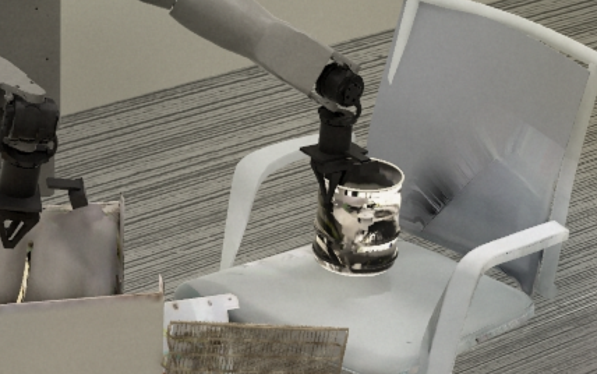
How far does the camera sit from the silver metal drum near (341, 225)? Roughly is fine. 4.3 metres.
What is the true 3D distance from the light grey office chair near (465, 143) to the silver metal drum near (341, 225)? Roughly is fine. 0.3 metres.
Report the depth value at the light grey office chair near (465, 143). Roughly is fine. 4.5 metres.
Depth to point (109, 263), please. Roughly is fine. 3.8 metres.
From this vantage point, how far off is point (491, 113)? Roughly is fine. 4.5 metres.
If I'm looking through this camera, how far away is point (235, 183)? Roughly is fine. 4.5 metres.
